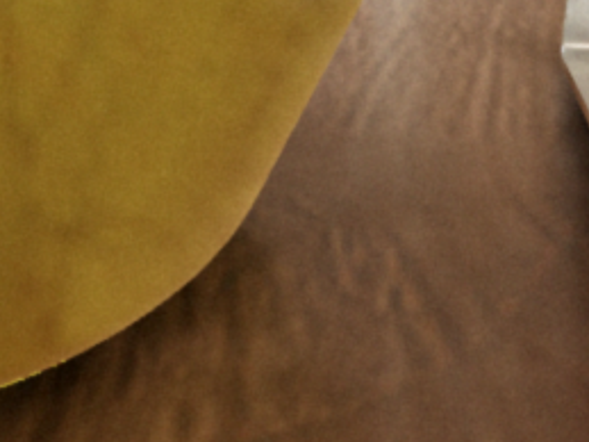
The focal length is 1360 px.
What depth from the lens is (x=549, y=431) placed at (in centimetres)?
14.5

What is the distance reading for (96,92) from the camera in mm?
110

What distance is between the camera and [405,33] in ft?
0.827

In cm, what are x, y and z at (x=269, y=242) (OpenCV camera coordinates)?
(-0.3, 0.3, 18.0)

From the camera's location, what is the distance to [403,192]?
0.636 ft

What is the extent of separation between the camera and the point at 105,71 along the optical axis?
10.9 centimetres

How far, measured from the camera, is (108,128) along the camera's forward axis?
0.377ft

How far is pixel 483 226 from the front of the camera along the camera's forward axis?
185 mm

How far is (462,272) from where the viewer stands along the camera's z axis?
174mm

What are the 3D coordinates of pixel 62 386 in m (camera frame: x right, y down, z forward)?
(-0.026, 0.018, 0.149)

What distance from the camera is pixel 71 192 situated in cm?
11.9
